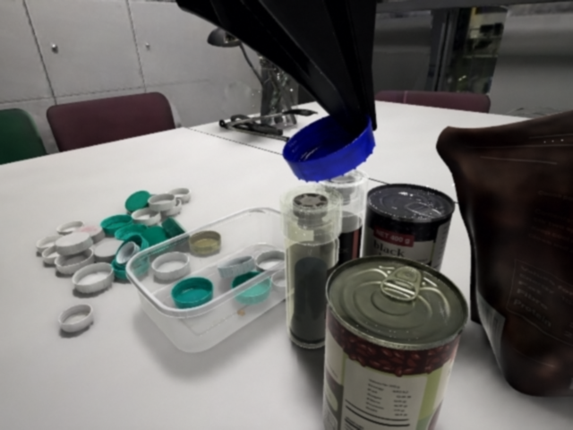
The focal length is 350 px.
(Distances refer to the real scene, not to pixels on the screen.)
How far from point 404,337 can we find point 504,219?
145 mm

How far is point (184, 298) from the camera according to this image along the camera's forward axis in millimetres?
357

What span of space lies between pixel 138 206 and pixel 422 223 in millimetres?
415

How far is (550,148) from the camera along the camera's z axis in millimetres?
220

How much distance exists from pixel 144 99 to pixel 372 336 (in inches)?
60.24

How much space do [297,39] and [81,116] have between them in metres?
1.43

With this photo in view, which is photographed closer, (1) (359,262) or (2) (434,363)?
(2) (434,363)

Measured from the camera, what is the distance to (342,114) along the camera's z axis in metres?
0.16

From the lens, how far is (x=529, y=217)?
24.2 centimetres

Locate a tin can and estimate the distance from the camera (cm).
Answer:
(378, 339), 16.6 cm

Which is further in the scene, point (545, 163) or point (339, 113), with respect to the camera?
point (545, 163)

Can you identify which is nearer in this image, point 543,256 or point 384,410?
point 384,410

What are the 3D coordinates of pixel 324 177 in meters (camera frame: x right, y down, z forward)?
(0.016, -0.016, 0.148)

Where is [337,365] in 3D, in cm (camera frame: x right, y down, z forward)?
(2.8, 8.3, 19.5)

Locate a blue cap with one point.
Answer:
(327, 160)

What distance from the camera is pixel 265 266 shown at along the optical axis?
15.89 inches

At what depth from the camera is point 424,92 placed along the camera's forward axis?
4.642 ft

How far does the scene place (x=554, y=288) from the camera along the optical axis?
0.24 metres

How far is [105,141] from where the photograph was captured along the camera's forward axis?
1392 mm
